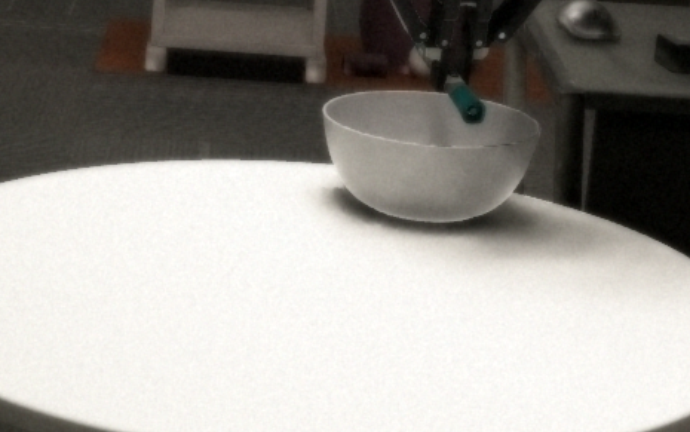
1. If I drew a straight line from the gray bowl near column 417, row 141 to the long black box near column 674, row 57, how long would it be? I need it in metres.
0.89 m.
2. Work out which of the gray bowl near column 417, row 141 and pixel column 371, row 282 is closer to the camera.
Pixel column 371, row 282.
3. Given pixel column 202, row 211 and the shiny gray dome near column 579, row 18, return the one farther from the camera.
The shiny gray dome near column 579, row 18.
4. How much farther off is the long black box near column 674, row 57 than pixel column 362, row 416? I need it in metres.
1.30 m.
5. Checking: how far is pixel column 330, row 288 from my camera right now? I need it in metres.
1.46 m.
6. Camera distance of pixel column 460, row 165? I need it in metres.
1.58 m.
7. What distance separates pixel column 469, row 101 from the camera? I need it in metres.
1.58 m.
